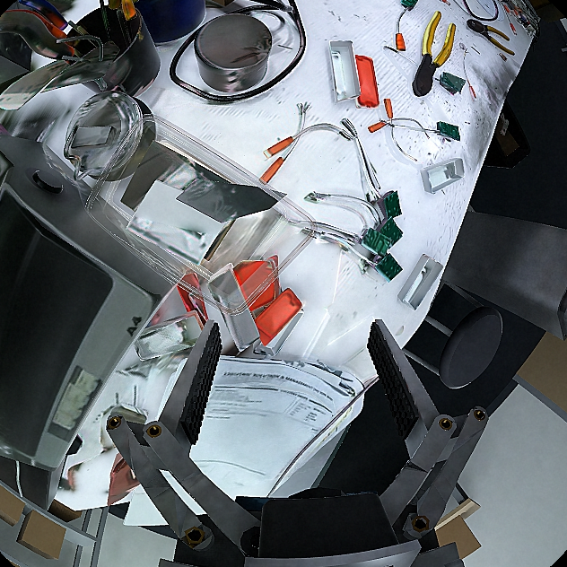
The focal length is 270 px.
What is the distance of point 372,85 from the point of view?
239 mm

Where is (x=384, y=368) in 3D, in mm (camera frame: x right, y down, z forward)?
(54, 45, 131)

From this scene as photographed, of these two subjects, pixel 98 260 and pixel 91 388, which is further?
pixel 91 388

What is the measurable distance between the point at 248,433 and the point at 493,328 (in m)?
0.972

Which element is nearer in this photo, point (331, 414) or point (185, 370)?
point (185, 370)

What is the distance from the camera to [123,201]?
0.204m

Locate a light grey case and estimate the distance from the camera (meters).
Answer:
[439, 178], 0.289 meters

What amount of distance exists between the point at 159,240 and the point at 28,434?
0.277 m

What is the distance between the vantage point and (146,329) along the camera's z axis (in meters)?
0.273

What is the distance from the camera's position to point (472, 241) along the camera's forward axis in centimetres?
42.7

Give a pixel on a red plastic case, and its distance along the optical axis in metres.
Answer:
(246,266), 0.264 metres

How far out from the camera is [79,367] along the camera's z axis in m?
0.167

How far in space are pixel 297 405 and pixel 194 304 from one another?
0.570 ft

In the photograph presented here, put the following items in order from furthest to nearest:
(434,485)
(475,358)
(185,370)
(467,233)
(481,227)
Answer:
(475,358), (467,233), (481,227), (185,370), (434,485)

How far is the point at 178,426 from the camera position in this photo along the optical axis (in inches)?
3.57

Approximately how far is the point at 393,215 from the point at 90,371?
34.1 centimetres

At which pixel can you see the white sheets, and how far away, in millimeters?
[226, 371], 285 millimeters

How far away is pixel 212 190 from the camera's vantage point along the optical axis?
0.680 ft

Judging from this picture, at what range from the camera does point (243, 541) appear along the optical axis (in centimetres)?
4.8

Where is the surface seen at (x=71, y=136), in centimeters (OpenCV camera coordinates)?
(-18.2, -12.7, 15.5)
